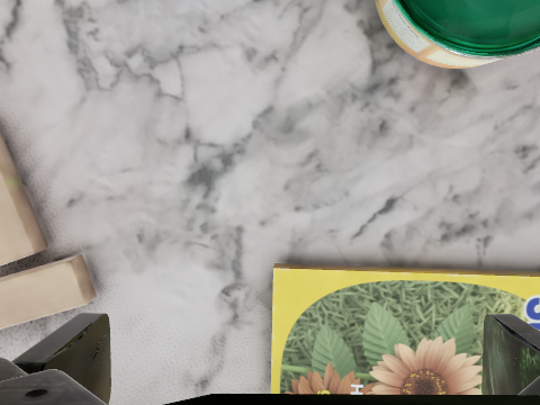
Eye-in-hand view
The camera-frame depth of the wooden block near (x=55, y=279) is 30.7 cm.
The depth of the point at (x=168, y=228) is 31.5 cm.
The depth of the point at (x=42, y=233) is 31.8 cm.
